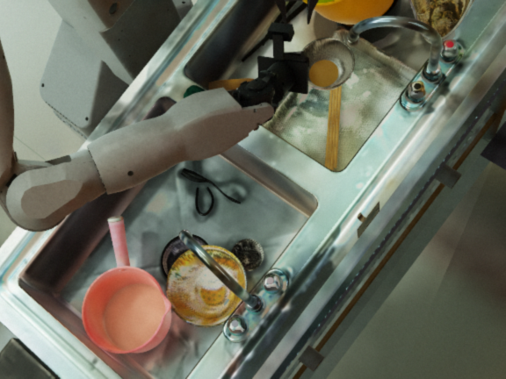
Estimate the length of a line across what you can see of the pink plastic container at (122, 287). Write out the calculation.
Real size: about 16.0 cm
Edge pixels: (81, 310), (148, 273)
Size in pixels = sqrt((148 - 81)^2 + (310 - 273)^2) = 77 px
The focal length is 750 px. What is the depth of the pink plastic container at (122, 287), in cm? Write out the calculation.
Depth = focal length * real size / size in pixels = 750 * 16.0 / 77 = 155.8 cm
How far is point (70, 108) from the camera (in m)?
2.086
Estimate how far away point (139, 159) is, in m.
1.301
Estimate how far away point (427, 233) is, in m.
2.094
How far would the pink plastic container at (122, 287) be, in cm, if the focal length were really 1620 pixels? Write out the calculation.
Depth = focal length * real size / size in pixels = 1620 * 16.0 / 77 = 336.6 cm
